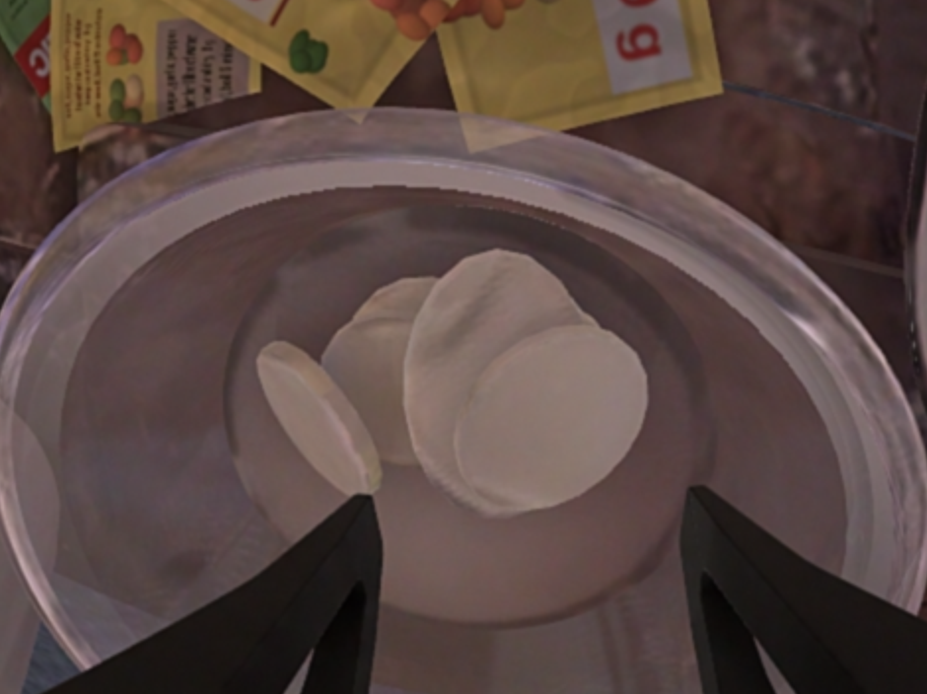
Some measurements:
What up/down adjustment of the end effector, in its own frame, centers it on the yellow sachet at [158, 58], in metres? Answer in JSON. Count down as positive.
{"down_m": -0.074}
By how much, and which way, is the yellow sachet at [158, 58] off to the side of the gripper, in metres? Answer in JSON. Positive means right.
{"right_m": -0.104}
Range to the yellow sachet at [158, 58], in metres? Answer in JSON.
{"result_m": 0.160}
